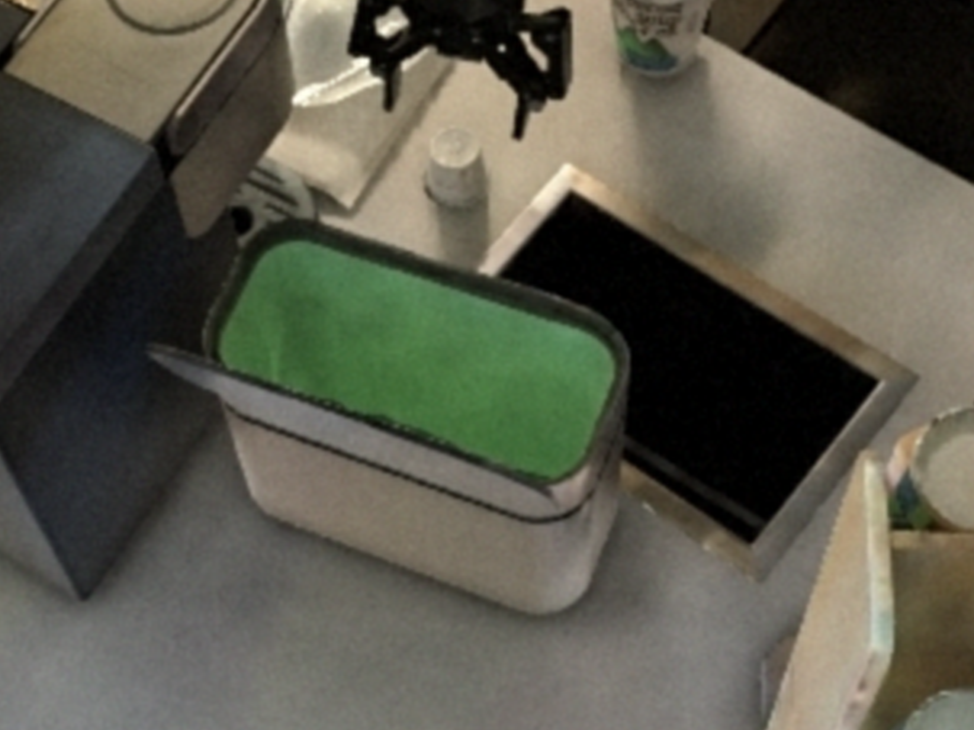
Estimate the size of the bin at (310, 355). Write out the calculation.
True size ≈ 26.8 cm
Edge pixels: (202, 326), (620, 484)
Size in the image = √((620 − 202)² + (484 − 326)²) = 447 px
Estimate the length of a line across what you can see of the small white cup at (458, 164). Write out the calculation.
True size ≈ 5.9 cm
Edge pixels: (458, 129), (458, 208)
Size in the image = 208 − 129 = 79 px
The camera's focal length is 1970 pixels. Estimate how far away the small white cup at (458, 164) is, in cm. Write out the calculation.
Depth = focal length × true size ÷ size in the image = 1970 × 5.9 ÷ 79 = 147.1 cm
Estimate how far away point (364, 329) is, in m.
1.271
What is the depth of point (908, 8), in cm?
250.6
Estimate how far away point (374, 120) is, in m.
1.487
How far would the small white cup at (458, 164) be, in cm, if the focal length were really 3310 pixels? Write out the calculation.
Depth = focal length × true size ÷ size in the image = 3310 × 5.9 ÷ 79 = 247.2 cm
